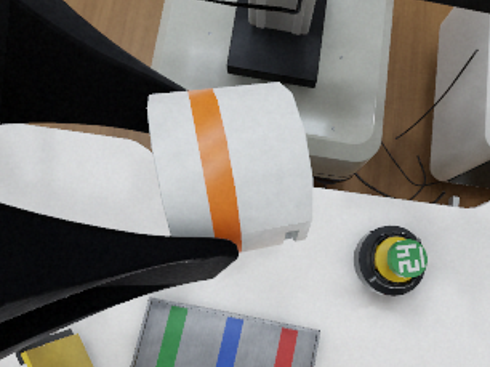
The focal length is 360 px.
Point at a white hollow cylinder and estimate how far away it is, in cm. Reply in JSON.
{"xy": [239, 135], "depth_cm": 11.5}
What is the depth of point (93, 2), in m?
1.154
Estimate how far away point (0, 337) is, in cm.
9.4
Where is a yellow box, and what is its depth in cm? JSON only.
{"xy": [210, 364], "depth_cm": 33.5}
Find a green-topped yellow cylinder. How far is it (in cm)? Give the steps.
Location: (393, 258)
Endpoints: (373, 259), (427, 259)
Apparent span = 427 − 373 = 54 px
Actual span ≈ 4.7 cm
Depth = focal length × actual span / apparent span = 360 × 4.7 / 54 = 31.3 cm
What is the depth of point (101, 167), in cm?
35.8
